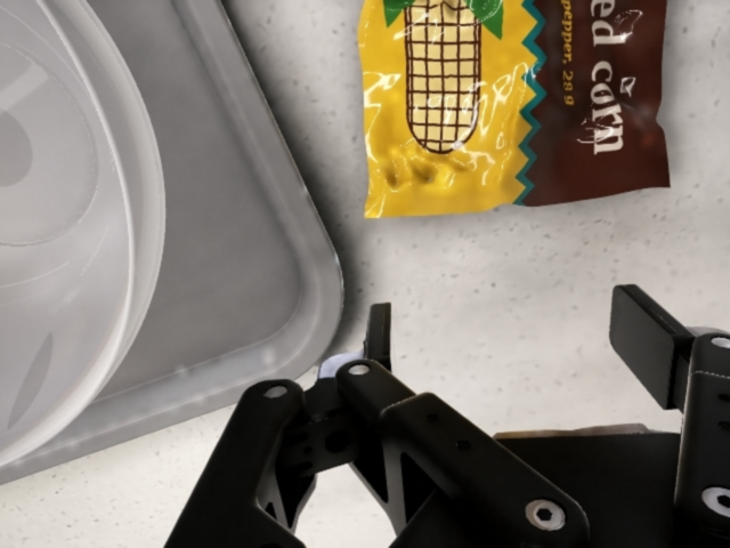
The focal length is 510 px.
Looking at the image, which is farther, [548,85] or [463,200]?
[463,200]

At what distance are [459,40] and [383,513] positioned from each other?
0.257m

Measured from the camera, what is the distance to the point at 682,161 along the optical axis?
218 mm

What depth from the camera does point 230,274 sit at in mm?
243

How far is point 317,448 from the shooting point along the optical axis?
11.6 centimetres

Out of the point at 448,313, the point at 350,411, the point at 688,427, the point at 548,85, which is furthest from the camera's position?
the point at 448,313

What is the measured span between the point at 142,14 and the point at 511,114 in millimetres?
148

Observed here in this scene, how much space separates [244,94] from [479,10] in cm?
9.1

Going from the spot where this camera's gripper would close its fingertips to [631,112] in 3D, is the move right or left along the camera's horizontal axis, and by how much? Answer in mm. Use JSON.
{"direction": "right", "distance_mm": 57}

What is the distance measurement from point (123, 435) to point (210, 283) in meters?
0.091

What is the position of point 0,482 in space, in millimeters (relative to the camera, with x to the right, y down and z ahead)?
(-188, 108, 275)

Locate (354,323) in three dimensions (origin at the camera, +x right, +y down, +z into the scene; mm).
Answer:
(-5, 25, 255)

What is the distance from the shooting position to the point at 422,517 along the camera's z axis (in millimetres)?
82

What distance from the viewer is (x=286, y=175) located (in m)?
0.209

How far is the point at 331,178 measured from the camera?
228 mm

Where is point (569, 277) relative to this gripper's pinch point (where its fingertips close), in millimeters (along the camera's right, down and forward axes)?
(54, -10, 71)

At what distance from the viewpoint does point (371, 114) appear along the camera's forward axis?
202 millimetres

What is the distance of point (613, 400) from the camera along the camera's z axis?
0.267 meters

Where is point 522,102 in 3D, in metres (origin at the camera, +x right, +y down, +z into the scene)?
(0.058, -0.063, 0.183)

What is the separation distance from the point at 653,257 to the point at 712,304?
0.140 feet

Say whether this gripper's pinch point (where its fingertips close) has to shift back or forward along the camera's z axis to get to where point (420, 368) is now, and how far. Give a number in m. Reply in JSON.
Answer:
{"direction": "forward", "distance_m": 0.093}

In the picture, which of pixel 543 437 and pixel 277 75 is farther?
pixel 277 75

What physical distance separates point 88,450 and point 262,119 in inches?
7.50

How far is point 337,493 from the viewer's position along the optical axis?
11.70 inches

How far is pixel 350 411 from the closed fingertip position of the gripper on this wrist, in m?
0.075

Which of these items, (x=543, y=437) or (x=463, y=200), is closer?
(x=543, y=437)

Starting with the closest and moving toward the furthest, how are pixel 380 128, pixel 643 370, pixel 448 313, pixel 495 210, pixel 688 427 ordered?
1. pixel 688 427
2. pixel 643 370
3. pixel 380 128
4. pixel 495 210
5. pixel 448 313
